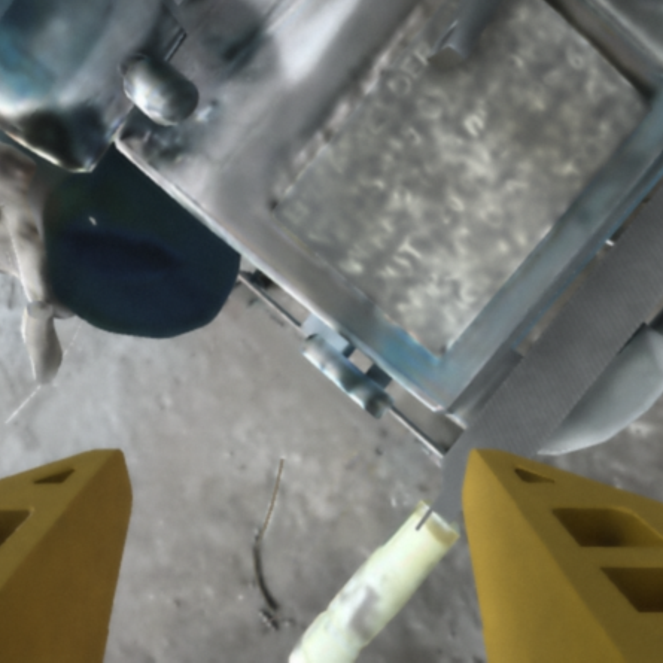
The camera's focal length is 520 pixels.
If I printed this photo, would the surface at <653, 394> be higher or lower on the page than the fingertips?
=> higher
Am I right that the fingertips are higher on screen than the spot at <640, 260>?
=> no
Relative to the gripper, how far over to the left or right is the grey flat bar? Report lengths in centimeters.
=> right 5.2 centimeters
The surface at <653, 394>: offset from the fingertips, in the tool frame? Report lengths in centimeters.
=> right 15.6 centimeters / down 7.9 centimeters / forward 11.6 centimeters
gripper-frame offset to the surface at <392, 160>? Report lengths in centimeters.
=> right 3.5 centimeters / up 1.8 centimeters / forward 14.4 centimeters
